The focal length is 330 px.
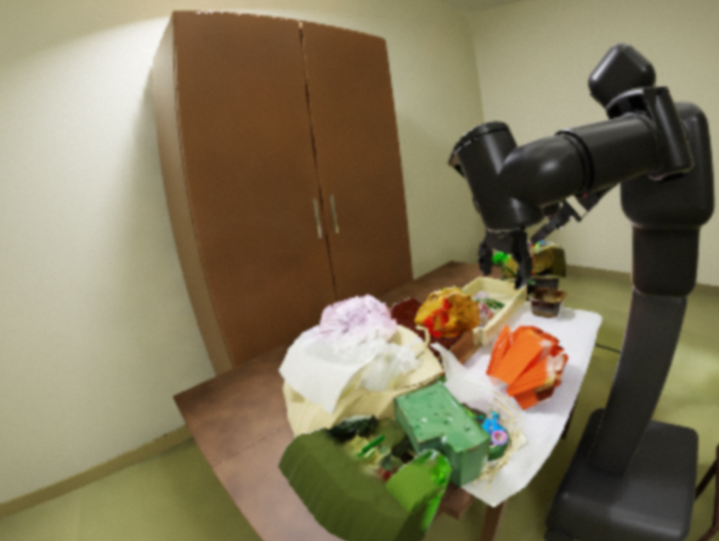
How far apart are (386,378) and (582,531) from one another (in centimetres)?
77.3

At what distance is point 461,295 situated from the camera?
36.36 inches

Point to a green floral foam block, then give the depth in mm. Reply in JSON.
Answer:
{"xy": [461, 436], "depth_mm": 491}

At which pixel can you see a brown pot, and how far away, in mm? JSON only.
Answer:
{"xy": [544, 305], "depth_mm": 985}

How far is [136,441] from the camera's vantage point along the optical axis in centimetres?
122.4

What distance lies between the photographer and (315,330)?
2.546 ft

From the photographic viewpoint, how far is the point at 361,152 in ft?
4.455

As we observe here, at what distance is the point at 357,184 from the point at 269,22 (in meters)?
0.759

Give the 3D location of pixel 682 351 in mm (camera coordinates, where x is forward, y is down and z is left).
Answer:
(1281, 499, -1915)

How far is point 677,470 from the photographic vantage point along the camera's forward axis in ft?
1.735

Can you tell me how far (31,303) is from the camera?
881 millimetres

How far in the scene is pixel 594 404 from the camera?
3.969 feet

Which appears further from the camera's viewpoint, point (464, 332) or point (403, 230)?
point (403, 230)

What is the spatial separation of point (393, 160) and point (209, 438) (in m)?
1.329

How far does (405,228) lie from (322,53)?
901 millimetres

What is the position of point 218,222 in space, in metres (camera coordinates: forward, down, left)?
(1.000, -0.153, 0.454)

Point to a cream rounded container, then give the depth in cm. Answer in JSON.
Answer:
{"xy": [373, 402], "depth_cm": 63.2}

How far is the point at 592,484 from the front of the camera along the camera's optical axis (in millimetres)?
639

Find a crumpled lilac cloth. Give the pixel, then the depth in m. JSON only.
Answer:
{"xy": [361, 327], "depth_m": 0.770}

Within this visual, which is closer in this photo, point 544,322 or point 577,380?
point 577,380

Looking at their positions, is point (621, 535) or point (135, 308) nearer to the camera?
point (621, 535)
